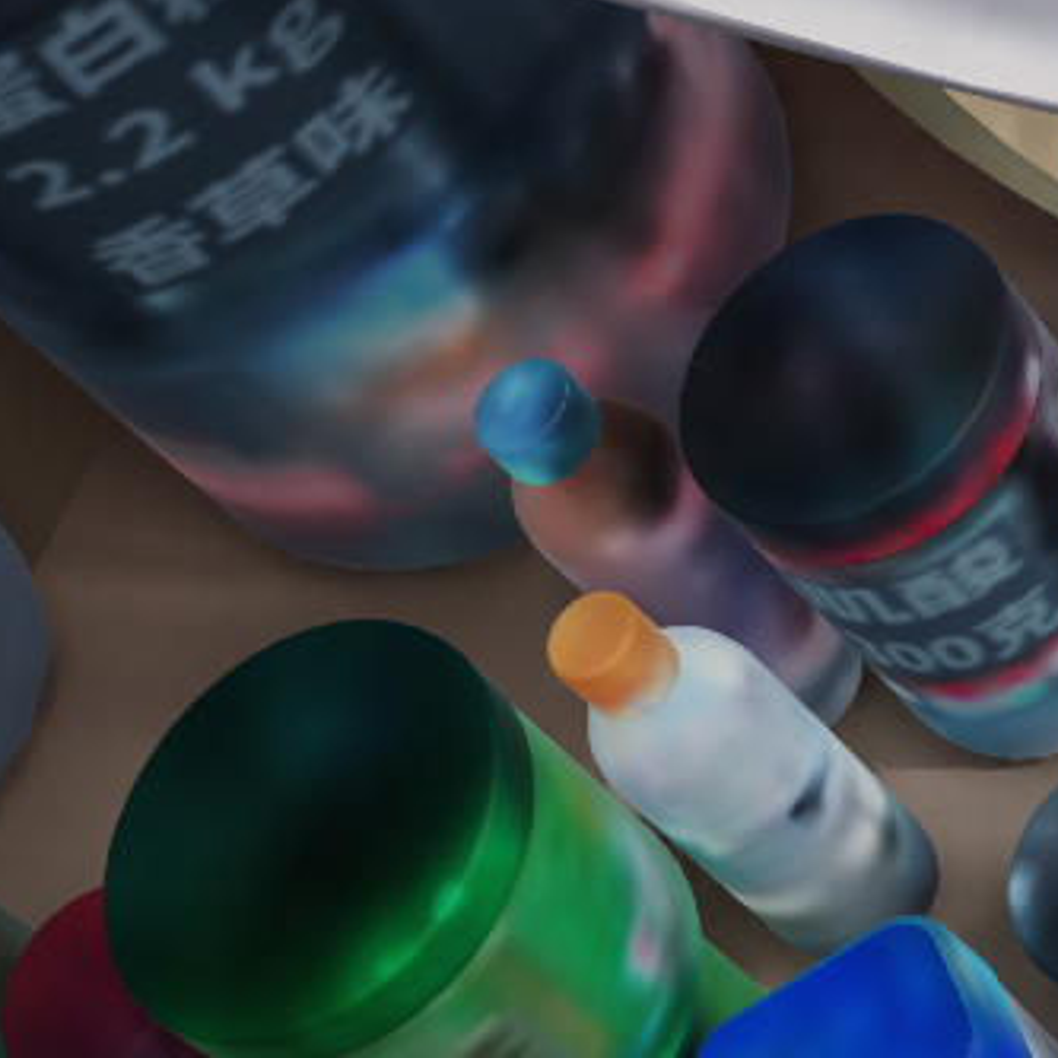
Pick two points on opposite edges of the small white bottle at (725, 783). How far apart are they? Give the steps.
Physical size ≈ 4.3 cm
Edge pixels: (670, 841), (800, 705)
Apparent size = sqrt((800 - 670)^2 + (841 - 705)^2) = 188 px
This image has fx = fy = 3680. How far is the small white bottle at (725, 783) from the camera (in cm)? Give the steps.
Distance = focal length * physical size / apparent size = 3680 * 4.3 / 188 = 84.2 cm
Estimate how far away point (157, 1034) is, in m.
0.779
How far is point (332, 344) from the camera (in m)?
0.926
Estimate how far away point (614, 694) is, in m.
0.798
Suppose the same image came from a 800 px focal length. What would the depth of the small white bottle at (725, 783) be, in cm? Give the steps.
Distance = focal length * physical size / apparent size = 800 * 4.3 / 188 = 18.3 cm
